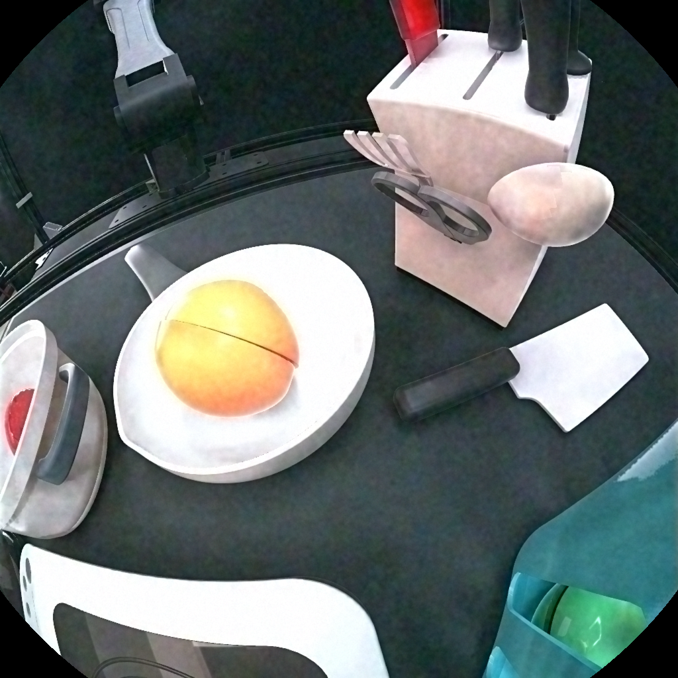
What's the as-the-crow-flies distance from the toy spoon at x=557, y=208 to the red handled utensil at x=422, y=40 in meters? Round it. Leave out the unit.
Answer:
0.08
Distance of the red handled utensil at x=422, y=40 from the lens in meters? Round it. Leave out the unit.
Answer:
0.06
Distance from camera to point x=487, y=416 minus distance to the toy fork at x=373, y=150: what is it in meters? Round it. Leave out the unit.
Answer:
0.03
How far does point x=85, y=140 lie from the point of view of this shot in meters? Round it. Leave out the unit.
Answer:
0.25
For this image, determine the depth of the round toy food at x=219, y=347. Measure in meters. Round it. Leave out the unit.
Answer:
0.08
How far is the toy cleaver at x=565, y=353 from me, looking through this camera in meters? Round it. Leave out the unit.
Answer:
0.12
What depth does the camera see the toy spoon at x=557, y=208 at in meters? Round it. Leave out the unit.
Answer:
0.05
